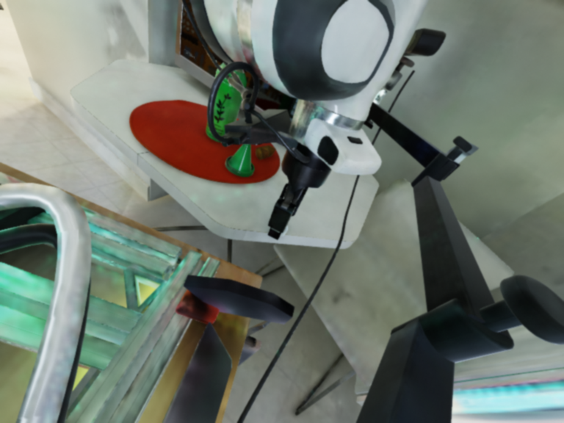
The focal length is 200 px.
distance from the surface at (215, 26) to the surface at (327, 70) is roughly 11.8 cm
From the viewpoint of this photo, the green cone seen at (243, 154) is 44.3 cm away.
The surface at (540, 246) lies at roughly 66.8 cm from the camera.
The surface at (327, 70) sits 14.1 cm from the camera.
